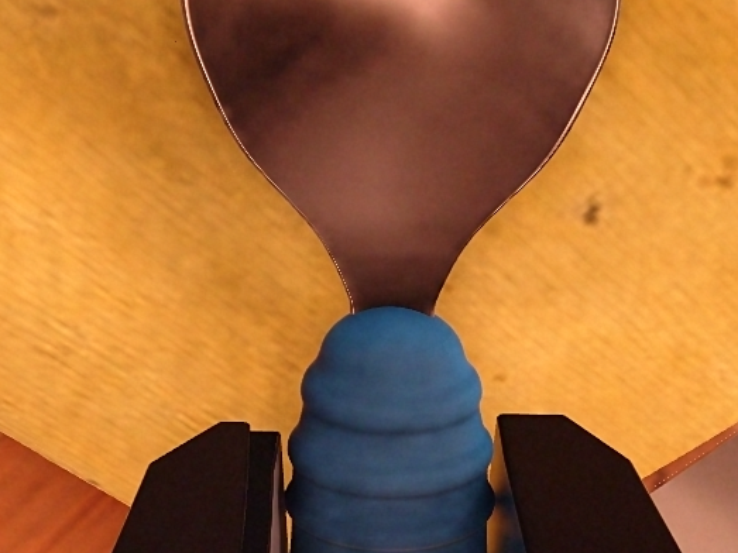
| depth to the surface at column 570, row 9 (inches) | 3.1 |
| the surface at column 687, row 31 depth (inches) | 4.1 |
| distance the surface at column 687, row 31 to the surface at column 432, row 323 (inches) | 1.6 |
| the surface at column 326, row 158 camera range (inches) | 3.4 |
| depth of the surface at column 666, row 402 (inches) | 5.3 |
